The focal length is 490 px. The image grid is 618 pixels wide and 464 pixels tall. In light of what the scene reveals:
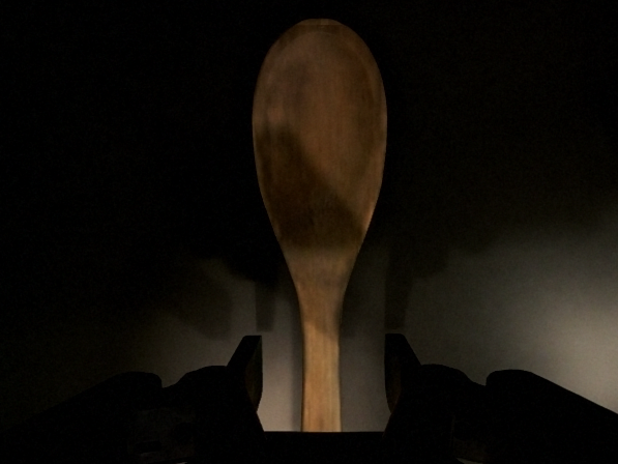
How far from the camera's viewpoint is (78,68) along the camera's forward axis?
18.0 cm

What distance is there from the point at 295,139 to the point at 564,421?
0.12 meters

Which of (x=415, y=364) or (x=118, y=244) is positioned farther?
(x=118, y=244)

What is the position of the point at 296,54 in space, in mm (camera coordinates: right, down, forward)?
(-4, -59, 165)

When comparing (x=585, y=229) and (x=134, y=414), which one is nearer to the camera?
(x=134, y=414)

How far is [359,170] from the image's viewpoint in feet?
0.57

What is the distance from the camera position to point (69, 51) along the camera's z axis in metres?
0.18

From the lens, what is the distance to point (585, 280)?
189 mm

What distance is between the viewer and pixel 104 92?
0.18 metres

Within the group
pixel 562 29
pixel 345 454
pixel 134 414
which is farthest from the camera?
pixel 562 29

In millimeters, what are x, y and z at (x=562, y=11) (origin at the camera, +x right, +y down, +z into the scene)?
(89, -77, 172)

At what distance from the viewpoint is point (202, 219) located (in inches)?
7.40

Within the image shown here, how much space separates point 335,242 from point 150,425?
0.287 ft

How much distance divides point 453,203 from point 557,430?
0.322 ft

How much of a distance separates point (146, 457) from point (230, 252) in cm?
8.4

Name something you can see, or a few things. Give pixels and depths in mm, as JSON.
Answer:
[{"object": "wooden spoon", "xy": [324, 105], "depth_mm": 173}]

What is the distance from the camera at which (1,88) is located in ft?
0.59

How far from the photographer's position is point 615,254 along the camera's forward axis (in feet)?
0.61
